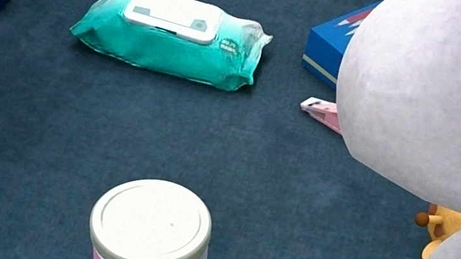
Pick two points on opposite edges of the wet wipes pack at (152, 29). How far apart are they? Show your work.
Real size ≈ 20.1 cm
Edges: (88, 12), (259, 58)
Apparent size = √((259 - 88)² + (58 - 12)²) = 177 px
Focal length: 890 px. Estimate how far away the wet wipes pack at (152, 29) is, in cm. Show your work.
Depth = focal length · real size / apparent size = 890 · 20.1 / 177 = 101.1 cm
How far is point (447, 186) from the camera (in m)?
0.428
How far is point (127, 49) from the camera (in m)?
0.987
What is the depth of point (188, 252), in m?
0.686
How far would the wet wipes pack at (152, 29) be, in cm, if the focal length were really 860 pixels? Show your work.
Depth = focal length · real size / apparent size = 860 · 20.1 / 177 = 97.7 cm
